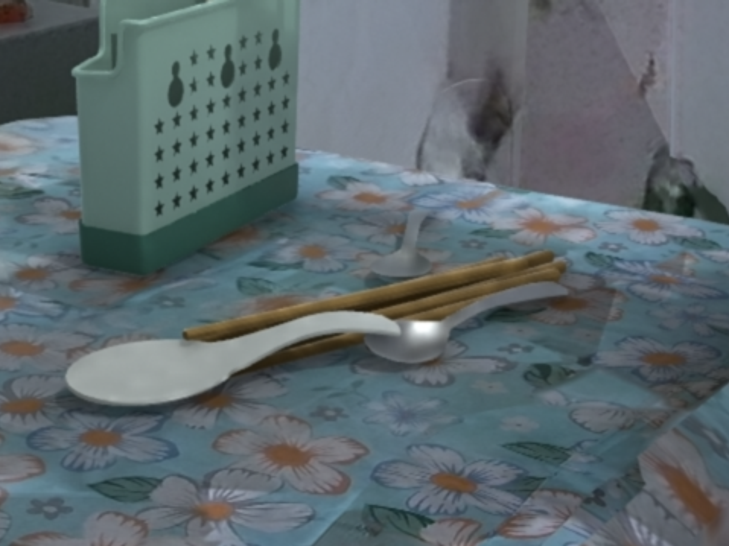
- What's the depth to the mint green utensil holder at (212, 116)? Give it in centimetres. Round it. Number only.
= 105
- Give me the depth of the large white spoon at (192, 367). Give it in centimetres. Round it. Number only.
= 86
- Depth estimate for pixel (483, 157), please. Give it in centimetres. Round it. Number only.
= 271
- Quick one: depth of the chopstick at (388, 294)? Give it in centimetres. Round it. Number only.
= 96
